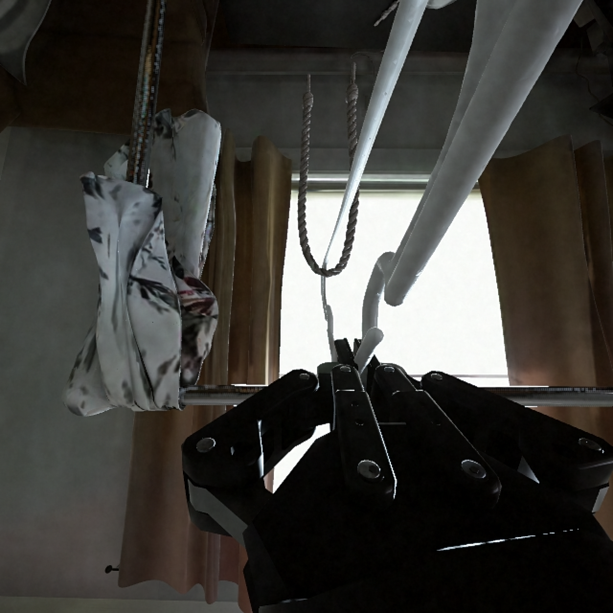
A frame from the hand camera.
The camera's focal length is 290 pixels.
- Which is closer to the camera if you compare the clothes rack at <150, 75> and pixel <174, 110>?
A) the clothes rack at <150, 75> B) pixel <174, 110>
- A
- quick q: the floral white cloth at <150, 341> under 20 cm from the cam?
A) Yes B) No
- B
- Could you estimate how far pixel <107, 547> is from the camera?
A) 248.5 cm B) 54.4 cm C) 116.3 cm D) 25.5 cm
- C
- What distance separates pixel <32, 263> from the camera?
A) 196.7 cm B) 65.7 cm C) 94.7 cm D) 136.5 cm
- D
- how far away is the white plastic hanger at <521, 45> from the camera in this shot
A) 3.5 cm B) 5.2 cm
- A
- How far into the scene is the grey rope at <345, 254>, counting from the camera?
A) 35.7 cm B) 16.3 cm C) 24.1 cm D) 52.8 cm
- A
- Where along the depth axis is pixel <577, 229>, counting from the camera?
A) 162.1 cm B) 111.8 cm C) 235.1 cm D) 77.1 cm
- B
